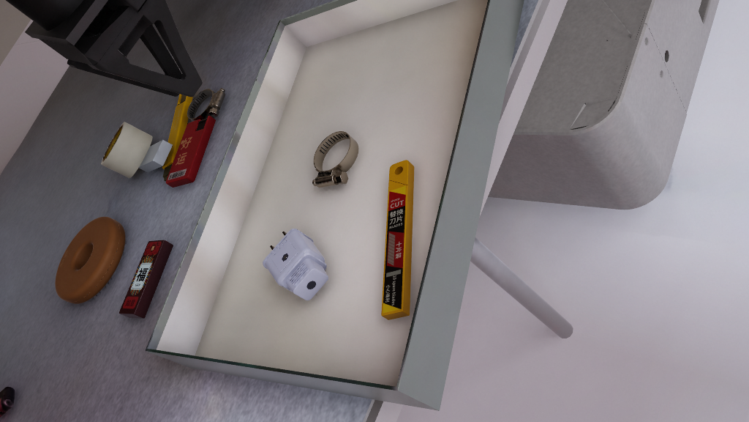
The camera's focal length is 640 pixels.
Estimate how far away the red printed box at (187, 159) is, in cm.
62.2
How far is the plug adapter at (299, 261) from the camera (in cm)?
43.5
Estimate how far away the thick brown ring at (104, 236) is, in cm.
57.3
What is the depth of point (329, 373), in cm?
37.7
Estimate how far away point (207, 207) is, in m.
0.48
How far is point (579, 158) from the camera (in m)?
0.77
